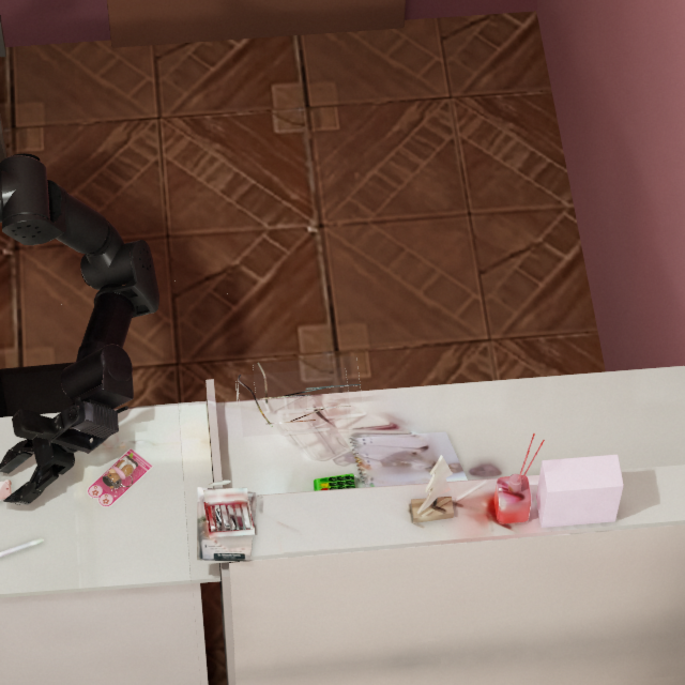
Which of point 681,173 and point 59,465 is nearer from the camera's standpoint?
point 59,465

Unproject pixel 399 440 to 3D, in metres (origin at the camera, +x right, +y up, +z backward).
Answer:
(0.111, -0.190, -4.584)

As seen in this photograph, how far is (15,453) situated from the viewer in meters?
4.47

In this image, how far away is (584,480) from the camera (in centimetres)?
427.4

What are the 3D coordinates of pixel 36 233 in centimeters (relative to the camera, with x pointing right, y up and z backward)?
(-55.6, 19.8, -429.0)

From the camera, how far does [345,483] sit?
177.29 inches

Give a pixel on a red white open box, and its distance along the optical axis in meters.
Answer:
(213, 497), 4.356 meters

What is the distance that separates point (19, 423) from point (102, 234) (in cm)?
40.8

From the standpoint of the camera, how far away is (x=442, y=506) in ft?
14.34

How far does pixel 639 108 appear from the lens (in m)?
5.19

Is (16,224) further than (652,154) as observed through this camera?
No

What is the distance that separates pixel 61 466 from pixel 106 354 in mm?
236

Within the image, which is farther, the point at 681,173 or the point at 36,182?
the point at 681,173

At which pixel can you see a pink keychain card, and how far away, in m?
(121,482), 4.517 m

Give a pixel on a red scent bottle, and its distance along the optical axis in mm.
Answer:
(512,511), 4331 mm

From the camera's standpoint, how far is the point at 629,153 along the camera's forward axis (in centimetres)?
533.4

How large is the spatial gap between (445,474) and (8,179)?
956 mm

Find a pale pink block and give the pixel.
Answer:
(580,485)

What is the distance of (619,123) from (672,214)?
0.56m

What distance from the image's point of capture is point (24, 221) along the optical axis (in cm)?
423.9

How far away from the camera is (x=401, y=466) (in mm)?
4553
